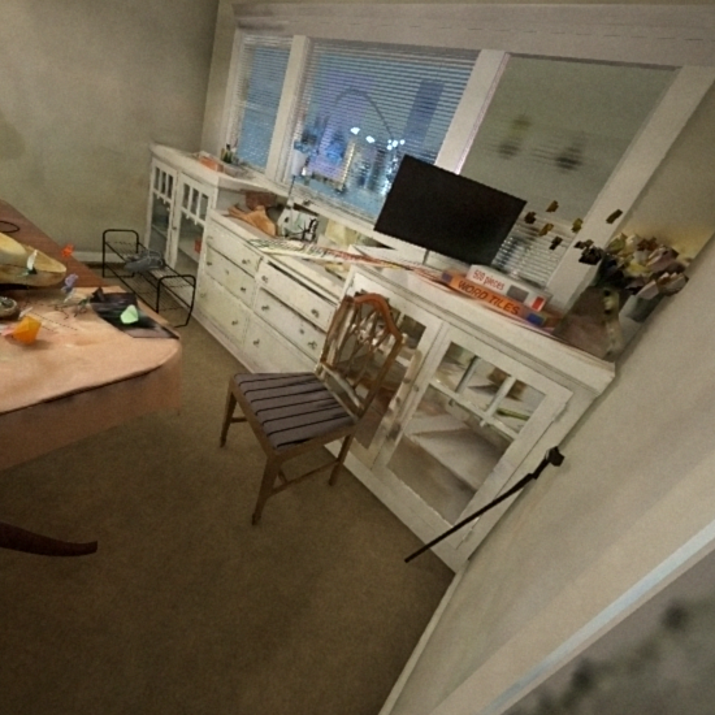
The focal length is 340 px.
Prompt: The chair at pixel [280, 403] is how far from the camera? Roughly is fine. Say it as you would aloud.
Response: One hundred forty-one centimetres

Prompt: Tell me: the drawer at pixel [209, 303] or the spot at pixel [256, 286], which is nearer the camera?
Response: The spot at pixel [256, 286]

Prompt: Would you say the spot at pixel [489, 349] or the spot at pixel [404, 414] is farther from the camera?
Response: The spot at pixel [404, 414]

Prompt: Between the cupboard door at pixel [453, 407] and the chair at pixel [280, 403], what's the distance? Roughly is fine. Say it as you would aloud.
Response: Seventy-two centimetres

